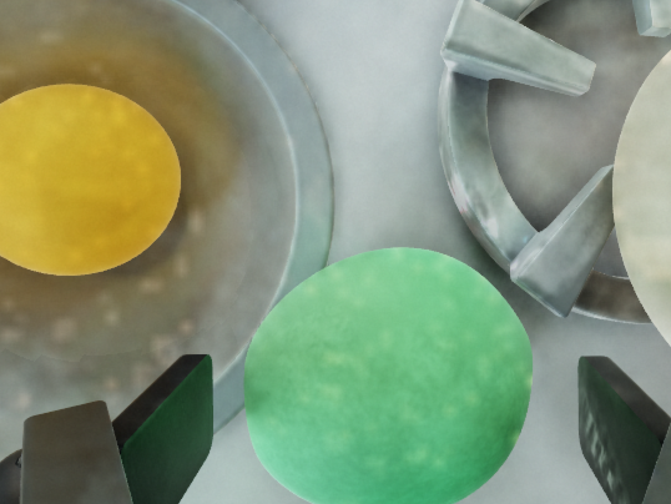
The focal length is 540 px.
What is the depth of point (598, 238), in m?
0.153
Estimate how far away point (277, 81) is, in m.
0.170
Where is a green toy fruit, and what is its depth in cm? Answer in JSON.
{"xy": [387, 419], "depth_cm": 10.5}
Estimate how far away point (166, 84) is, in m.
0.210
